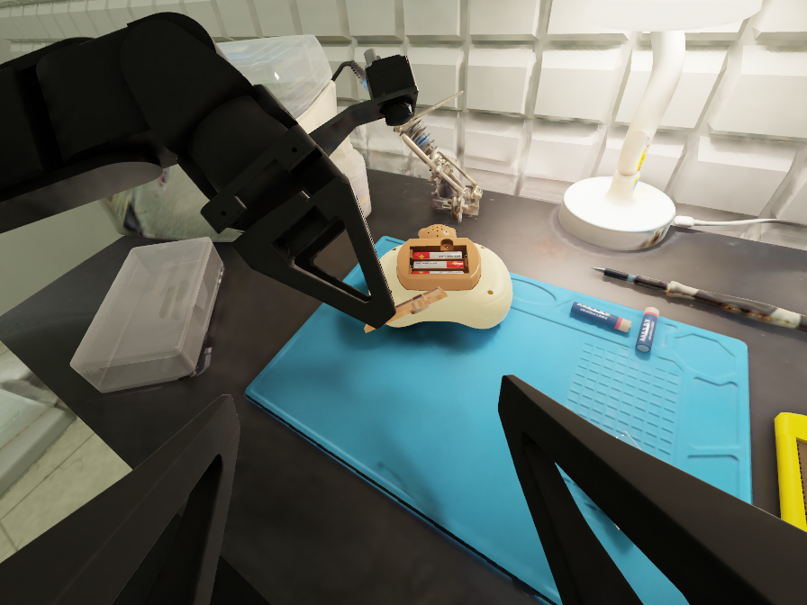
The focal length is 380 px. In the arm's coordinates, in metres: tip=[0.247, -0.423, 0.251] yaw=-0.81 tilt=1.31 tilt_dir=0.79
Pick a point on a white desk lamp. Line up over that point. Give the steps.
White desk lamp: at (594, 220)
Spot straight below the gripper: (405, 549)
Offset right in the picture ≈ 0.225 m
Offset up in the picture ≈ 0.245 m
Picture right, in the arm's axes = (cos(yaw), sin(yaw)) = (cos(-0.81), sin(-0.81)) = (0.689, -0.724)
Picture up, in the arm's axes = (-sin(yaw), cos(yaw)) = (0.724, 0.689)
Move = offset right × picture right + offset up × picture up = 0.225 × (0.689, -0.724) + 0.245 × (0.724, 0.689) = (0.332, 0.006) m
Target = tip + move = (0.247, -0.423) + (0.332, 0.006) = (0.579, -0.417) m
Length of the move = √(0.332² + 0.006²) = 0.332 m
Lined up to begin with (within 0.02 m)? 0.332 ≥ 0.02, so no
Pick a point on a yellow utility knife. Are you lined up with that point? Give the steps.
Yellow utility knife: at (796, 464)
Spot straight below the gripper: (405, 549)
Offset right in the picture ≈ 0.233 m
Offset up in the picture ≈ 0.020 m
Picture right, in the arm's axes = (cos(yaw), sin(yaw)) = (cos(-0.81), sin(-0.81)) = (0.689, -0.724)
Picture up, in the arm's axes = (-sin(yaw), cos(yaw)) = (0.724, 0.689)
Move = offset right × picture right + offset up × picture up = 0.233 × (0.689, -0.724) + 0.020 × (0.724, 0.689) = (0.175, -0.155) m
Target = tip + move = (0.247, -0.423) + (0.175, -0.155) = (0.422, -0.578) m
Length of the move = √(0.175² + (-0.155)²) = 0.234 m
Lined up (within 0.02 m)? 0.234 ≥ 0.02, so no
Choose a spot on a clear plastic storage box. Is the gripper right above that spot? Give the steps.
Clear plastic storage box: at (154, 320)
Spot straight below the gripper: (405, 549)
Offset right in the picture ≈ -0.197 m
Offset up in the picture ≈ 0.173 m
Picture right, in the arm's axes = (cos(yaw), sin(yaw)) = (cos(-0.81), sin(-0.81)) = (0.689, -0.724)
Picture up, in the arm's axes = (-sin(yaw), cos(yaw)) = (0.724, 0.689)
Move = offset right × picture right + offset up × picture up = -0.197 × (0.689, -0.724) + 0.173 × (0.724, 0.689) = (-0.010, 0.262) m
Target = tip + move = (0.247, -0.423) + (-0.010, 0.262) = (0.237, -0.161) m
Length of the move = √((-0.010)² + 0.262²) = 0.262 m
Lined up (within 0.02 m)? 0.262 ≥ 0.02, so no
